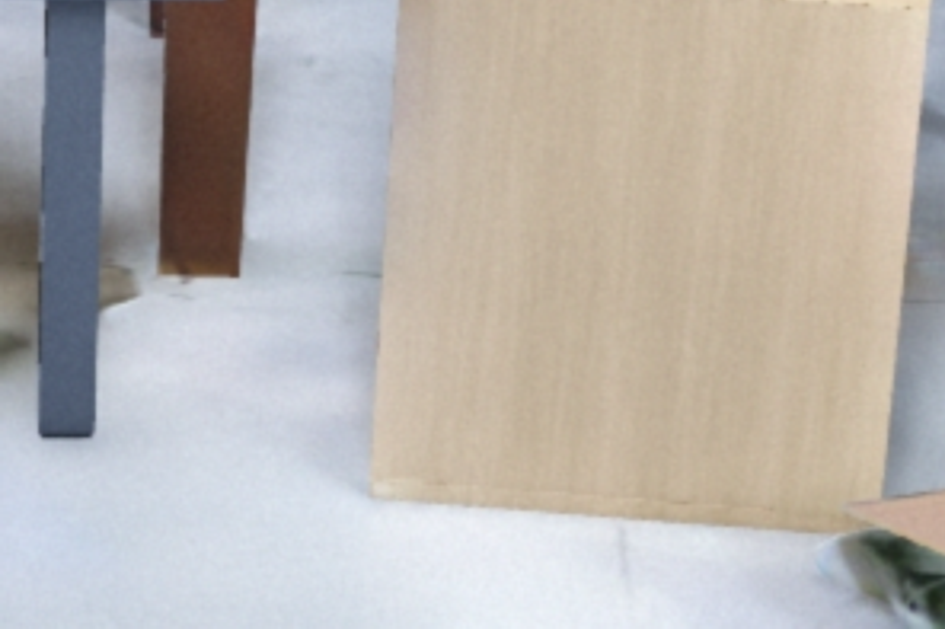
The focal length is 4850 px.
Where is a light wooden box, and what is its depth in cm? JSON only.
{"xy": [569, 164], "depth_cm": 347.9}
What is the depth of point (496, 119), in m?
3.466
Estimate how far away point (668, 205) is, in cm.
349.1
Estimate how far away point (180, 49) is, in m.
3.839
